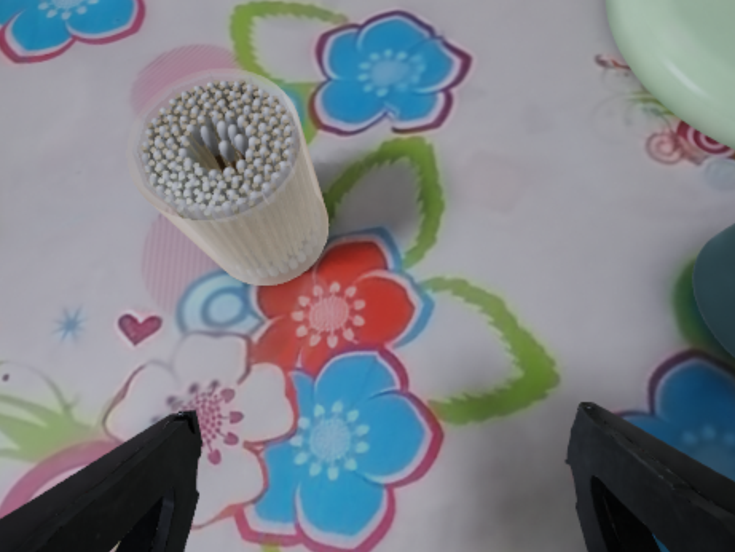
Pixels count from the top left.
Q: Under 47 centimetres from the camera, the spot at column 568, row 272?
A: Yes.
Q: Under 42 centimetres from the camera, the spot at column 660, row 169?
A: Yes.
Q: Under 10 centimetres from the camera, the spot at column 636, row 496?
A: Yes.
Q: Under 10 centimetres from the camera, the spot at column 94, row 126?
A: No.
